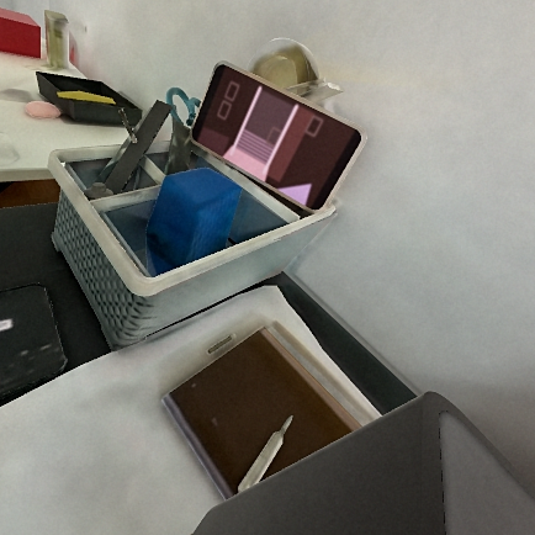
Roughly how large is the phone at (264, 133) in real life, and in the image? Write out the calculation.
Actual size ≈ 16.7 cm
Opposite edges: (201, 102), (346, 174)
Size in the image = √((346 − 201)² + (174 − 102)²) = 162 px
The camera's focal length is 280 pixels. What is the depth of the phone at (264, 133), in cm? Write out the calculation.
Distance from the camera = focal length × actual size ÷ size in the image = 280 × 16.7 ÷ 162 = 28.9 cm
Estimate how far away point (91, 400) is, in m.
0.17
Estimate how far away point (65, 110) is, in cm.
47.8
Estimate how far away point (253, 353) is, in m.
0.23
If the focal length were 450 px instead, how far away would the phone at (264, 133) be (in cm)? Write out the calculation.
Distance from the camera = focal length × actual size ÷ size in the image = 450 × 16.7 ÷ 162 = 46.4 cm
